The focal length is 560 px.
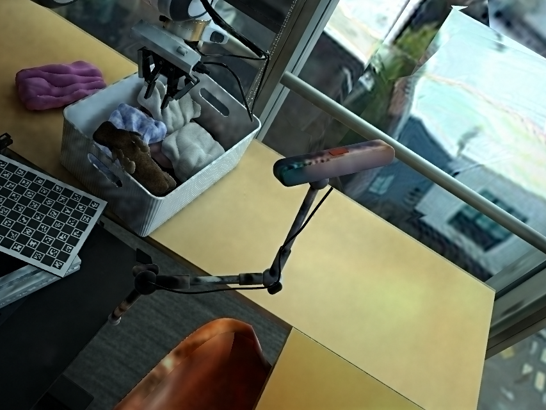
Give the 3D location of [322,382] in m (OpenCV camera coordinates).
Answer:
(0.107, 0.381, 1.203)

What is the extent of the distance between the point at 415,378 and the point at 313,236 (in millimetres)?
414

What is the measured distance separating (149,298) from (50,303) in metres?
0.928

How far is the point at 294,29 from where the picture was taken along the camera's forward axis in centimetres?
133.9

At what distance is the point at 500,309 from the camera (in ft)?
5.953

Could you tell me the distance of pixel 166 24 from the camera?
3.487 feet

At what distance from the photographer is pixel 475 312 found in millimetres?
1494

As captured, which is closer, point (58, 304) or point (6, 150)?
point (58, 304)

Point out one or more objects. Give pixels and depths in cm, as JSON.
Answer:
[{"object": "brown plush animal", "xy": [151, 180], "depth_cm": 114.1}, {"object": "pink cloth", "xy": [82, 82], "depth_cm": 139.0}, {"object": "calibration board", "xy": [8, 211], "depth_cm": 107.5}]

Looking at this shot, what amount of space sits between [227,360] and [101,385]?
740 mm

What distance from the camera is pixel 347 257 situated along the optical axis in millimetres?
1433

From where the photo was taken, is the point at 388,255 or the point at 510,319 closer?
the point at 388,255

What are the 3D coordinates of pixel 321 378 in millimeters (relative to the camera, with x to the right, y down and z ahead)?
(103, 375, 1205)

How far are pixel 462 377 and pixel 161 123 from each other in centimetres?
93.9

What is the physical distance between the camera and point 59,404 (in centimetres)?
165.3

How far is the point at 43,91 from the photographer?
132.3 centimetres

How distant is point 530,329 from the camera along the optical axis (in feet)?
5.485

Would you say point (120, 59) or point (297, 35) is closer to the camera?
point (297, 35)
